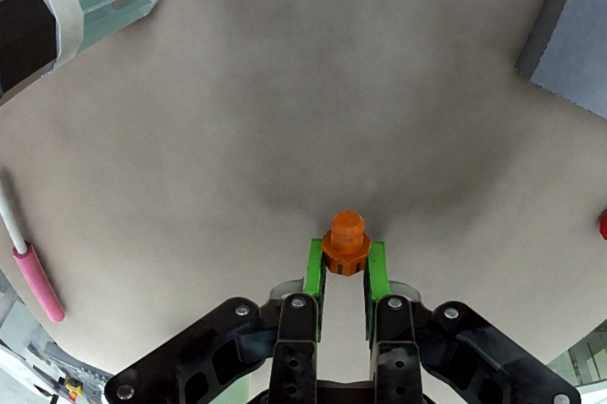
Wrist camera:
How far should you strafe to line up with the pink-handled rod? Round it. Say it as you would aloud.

left twenty-five centimetres

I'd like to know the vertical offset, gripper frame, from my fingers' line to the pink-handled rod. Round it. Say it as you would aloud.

down four centimetres

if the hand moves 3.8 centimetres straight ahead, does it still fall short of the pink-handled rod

no

